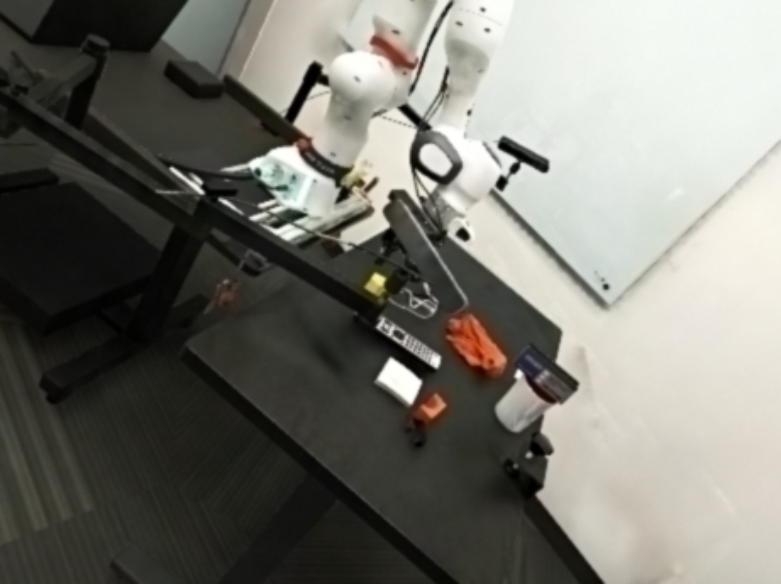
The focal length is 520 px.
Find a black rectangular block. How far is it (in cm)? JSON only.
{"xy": [542, 368], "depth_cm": 103.0}
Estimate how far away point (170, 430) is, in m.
1.536
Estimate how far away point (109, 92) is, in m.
1.200
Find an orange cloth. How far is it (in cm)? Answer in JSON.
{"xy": [468, 327], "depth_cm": 124.0}
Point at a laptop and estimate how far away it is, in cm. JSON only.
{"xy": [100, 12], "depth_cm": 121.4}
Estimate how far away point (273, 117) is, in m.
1.532
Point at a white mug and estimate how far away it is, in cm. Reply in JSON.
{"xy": [526, 407], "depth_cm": 103.3}
